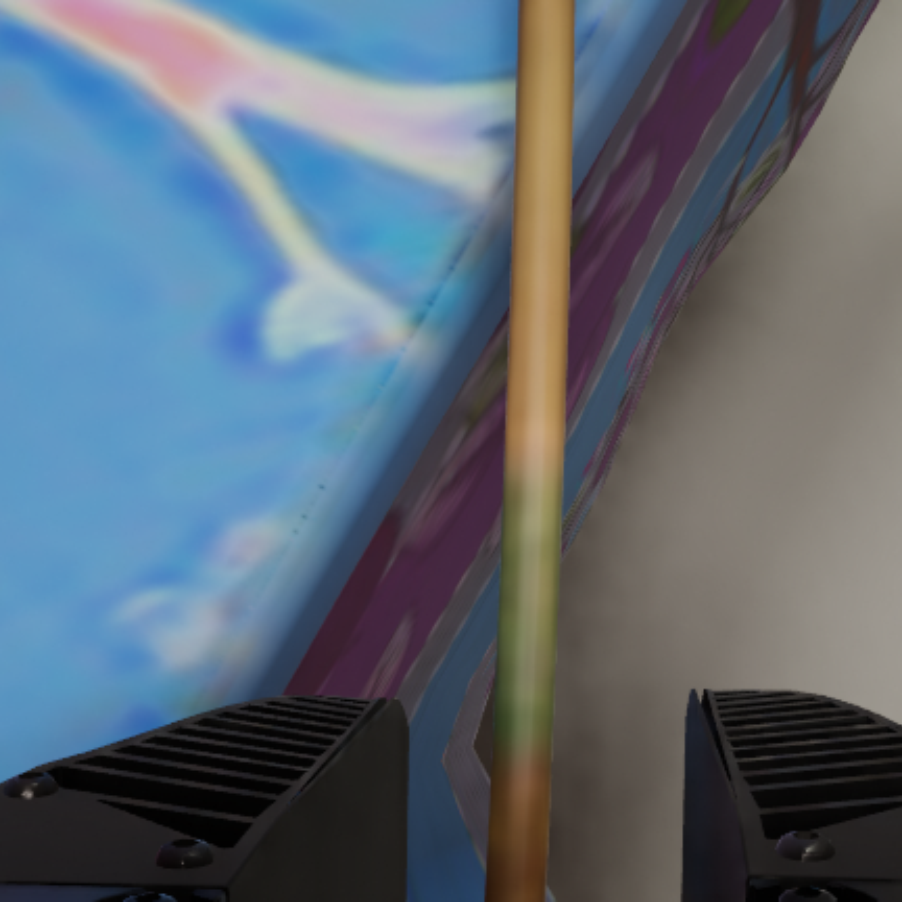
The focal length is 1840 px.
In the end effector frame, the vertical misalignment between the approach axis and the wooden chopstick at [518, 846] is 7 millimeters down.
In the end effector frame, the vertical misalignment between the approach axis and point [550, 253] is 54 millimeters up.
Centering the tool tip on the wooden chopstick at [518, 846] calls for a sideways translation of 3 millimeters to the left.
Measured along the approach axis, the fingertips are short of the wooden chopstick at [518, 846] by 10 millimeters.
